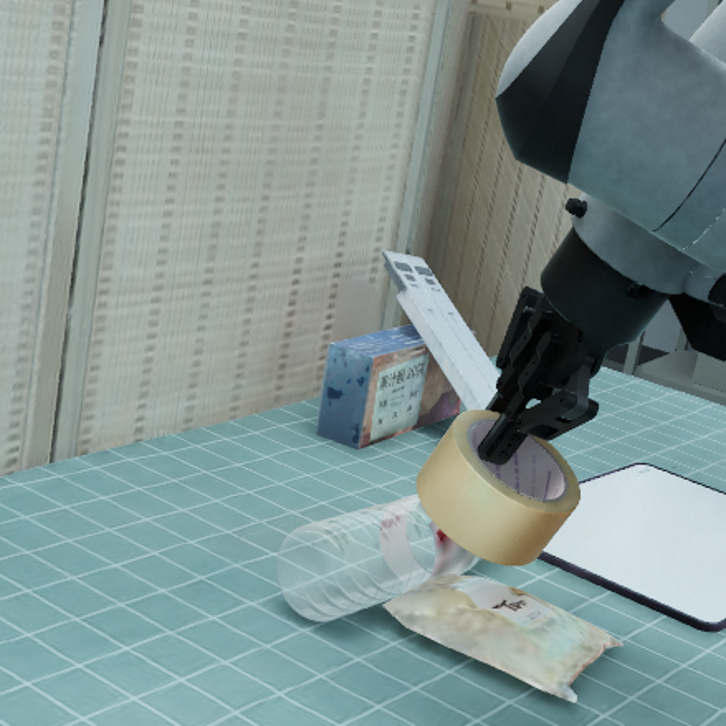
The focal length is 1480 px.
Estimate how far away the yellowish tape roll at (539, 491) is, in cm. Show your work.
Real size ≈ 9.5 cm
Edges: (436, 446), (557, 531)
Size in the image = √((557 − 436)² + (531 − 446)²) = 148 px
Distance = focal length × real size / size in the image = 1480 × 9.5 / 148 = 95.0 cm
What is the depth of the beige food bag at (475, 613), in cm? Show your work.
Real size ≈ 12.8 cm
Edges: (415, 586), (588, 665)
Size in the image = √((588 − 415)² + (665 − 586)²) = 190 px
Distance = focal length × real size / size in the image = 1480 × 12.8 / 190 = 99.7 cm
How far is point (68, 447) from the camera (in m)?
1.214
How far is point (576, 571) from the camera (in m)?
1.140
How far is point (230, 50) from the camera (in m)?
1.240
